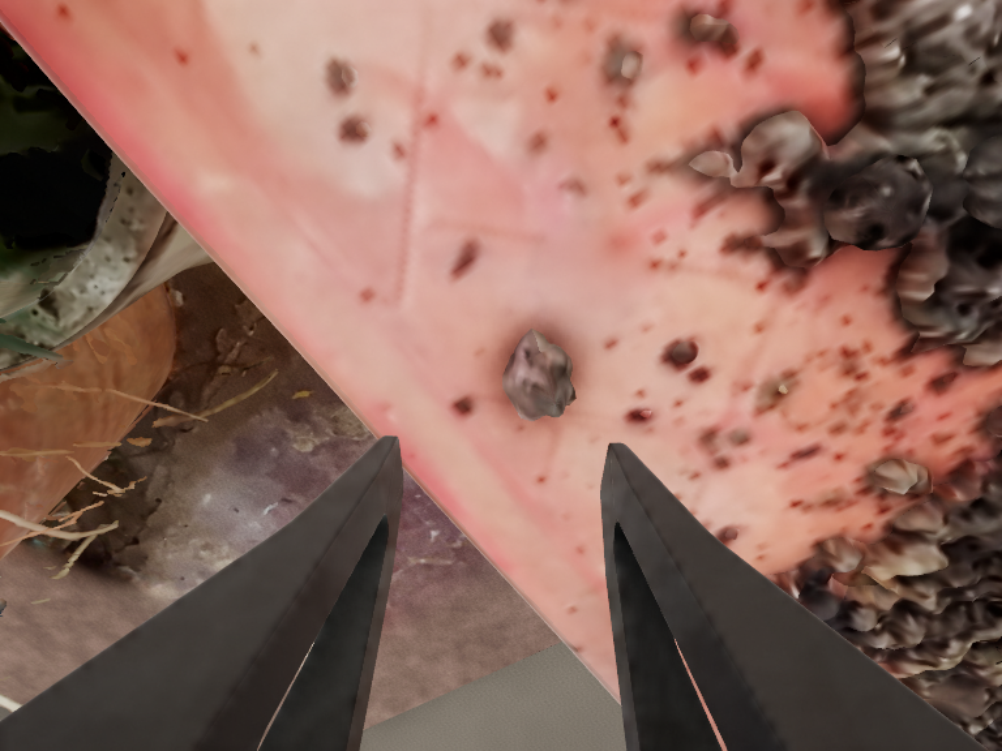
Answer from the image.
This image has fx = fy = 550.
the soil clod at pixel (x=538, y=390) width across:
2.0 centimetres
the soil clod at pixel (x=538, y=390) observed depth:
13.6 centimetres
